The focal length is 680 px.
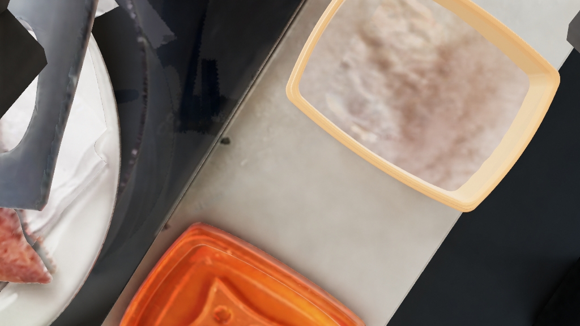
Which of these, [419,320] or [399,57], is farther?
[419,320]

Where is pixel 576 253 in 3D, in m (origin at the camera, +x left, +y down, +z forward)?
(-0.244, 0.077, 0.575)

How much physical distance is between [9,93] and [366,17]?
9.02 inches

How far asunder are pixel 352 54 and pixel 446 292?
12.88 inches

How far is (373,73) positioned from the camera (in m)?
0.310

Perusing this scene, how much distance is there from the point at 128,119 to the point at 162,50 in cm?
3.6

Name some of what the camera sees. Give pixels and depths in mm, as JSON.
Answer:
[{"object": "orange plastic tub", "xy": [464, 86], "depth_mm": 313}]

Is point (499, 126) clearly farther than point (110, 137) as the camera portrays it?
Yes

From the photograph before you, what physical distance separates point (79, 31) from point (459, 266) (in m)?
0.461

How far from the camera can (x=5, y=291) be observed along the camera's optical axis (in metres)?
0.258

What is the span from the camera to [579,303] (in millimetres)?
539

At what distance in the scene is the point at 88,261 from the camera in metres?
0.252

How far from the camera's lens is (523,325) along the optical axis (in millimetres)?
581

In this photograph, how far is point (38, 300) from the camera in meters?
0.255

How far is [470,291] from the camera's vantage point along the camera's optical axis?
0.576 m

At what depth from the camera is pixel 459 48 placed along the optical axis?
0.312m

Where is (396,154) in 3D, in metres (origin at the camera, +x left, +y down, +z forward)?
(-0.050, -0.004, 0.315)

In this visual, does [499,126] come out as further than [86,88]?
Yes
